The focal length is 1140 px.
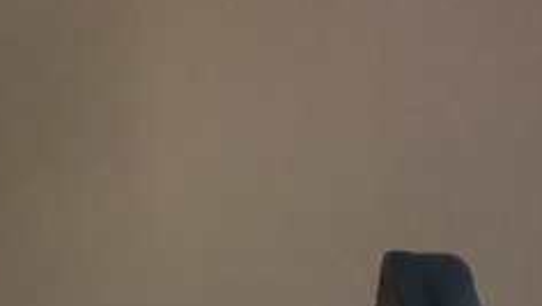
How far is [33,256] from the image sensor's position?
29.0 cm

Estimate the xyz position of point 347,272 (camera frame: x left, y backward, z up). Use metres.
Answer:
(-0.020, -0.294, -0.030)

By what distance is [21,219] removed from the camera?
29.1 cm

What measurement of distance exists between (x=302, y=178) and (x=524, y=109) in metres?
0.060

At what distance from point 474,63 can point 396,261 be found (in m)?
0.221

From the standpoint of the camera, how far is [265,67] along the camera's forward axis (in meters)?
0.299

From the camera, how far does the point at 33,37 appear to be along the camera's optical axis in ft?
0.973

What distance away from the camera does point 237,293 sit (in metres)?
0.292

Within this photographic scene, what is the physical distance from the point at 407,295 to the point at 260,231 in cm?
21.1

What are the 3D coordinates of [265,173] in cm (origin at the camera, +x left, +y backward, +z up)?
(0.2, -29.6, -0.5)

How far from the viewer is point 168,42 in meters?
0.298

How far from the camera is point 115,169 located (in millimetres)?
294

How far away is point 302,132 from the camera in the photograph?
297 millimetres

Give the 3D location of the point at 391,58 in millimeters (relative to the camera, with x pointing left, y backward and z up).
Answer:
(-31, -301, 25)

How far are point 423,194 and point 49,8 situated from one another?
4.30 inches

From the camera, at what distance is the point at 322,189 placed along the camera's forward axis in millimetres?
296
